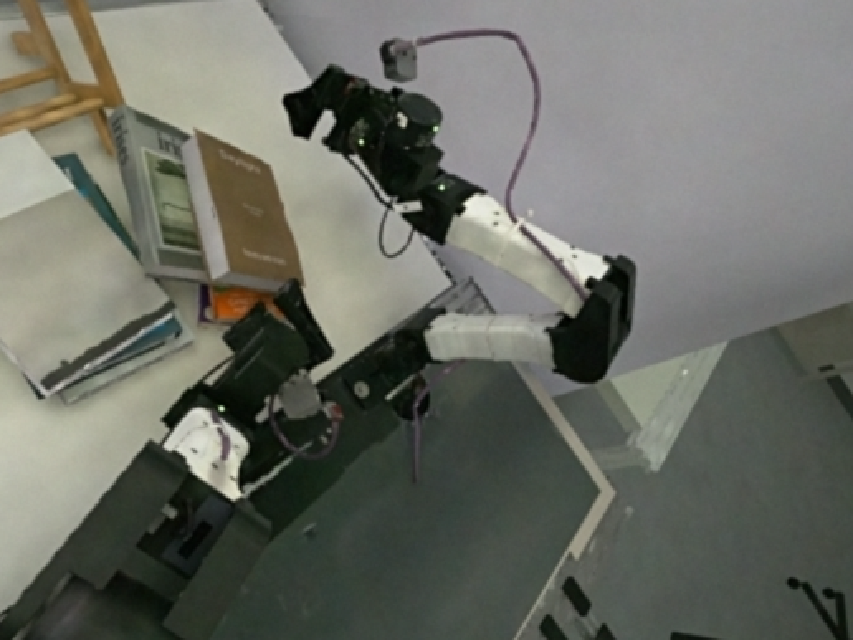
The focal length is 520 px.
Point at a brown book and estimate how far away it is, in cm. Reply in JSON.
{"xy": [238, 209], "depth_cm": 70.2}
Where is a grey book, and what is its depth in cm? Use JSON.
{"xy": [142, 149], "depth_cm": 64.9}
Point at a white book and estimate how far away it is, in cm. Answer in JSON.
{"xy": [187, 339], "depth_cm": 70.7}
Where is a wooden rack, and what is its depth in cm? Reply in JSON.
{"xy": [80, 91], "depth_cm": 71.9}
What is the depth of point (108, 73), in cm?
66.2
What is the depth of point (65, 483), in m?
0.614
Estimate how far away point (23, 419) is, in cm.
61.4
